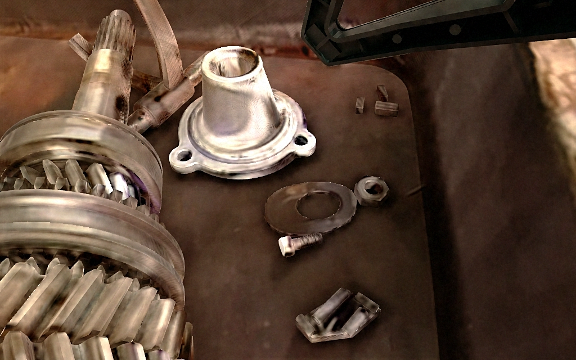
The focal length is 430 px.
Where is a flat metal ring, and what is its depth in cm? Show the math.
Position in the image: (279, 208)
Opposite edges: (264, 214), (357, 203)
Span in pixels = √((357 − 264)² + (214 − 203)²) = 94 px
Physical span ≈ 5.2 cm
Distance from the camera = focal length × physical span / span in pixels = 430 × 5.2 / 94 = 23.8 cm
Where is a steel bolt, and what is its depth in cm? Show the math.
Position in the image: (289, 245)
Opposite edges: (279, 248), (322, 237)
Span in pixels = √((322 − 279)² + (248 − 237)²) = 44 px
Physical span ≈ 2.3 cm
Distance from the camera = focal length × physical span / span in pixels = 430 × 2.3 / 44 = 22.5 cm
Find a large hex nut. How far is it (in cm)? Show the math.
Position in the image: (367, 184)
Opposite edges: (354, 188), (388, 194)
Span in pixels = √((388 − 354)² + (194 − 188)²) = 35 px
Physical span ≈ 1.9 cm
Distance from the camera = focal length × physical span / span in pixels = 430 × 1.9 / 35 = 23.3 cm
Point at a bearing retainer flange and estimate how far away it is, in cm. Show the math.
Position in the image: (253, 146)
Opposite edges: (239, 179), (253, 50)
Span in pixels = √((253 − 239)² + (179 − 50)²) = 130 px
Physical span ≈ 7.0 cm
Distance from the camera = focal length × physical span / span in pixels = 430 × 7.0 / 130 = 23.2 cm
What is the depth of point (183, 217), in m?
0.236
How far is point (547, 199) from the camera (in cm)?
13.9
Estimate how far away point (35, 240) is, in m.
0.125
